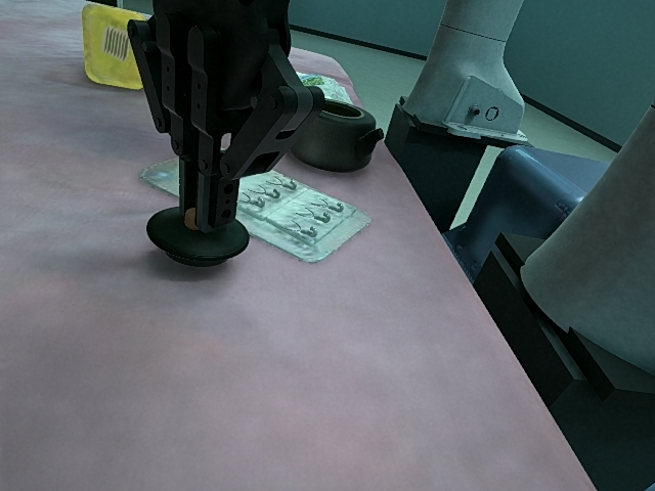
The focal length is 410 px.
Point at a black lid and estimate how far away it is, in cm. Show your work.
Location: (227, 239)
Edge pixels: (146, 225), (244, 250)
Size in the image = sqrt((244 - 146)^2 + (250 - 225)^2) = 101 px
Physical size ≈ 5.8 cm
Depth = focal length * physical size / size in the image = 410 * 5.8 / 101 = 23.5 cm
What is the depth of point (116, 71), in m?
0.49
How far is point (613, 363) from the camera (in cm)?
25.1
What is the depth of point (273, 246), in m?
0.29
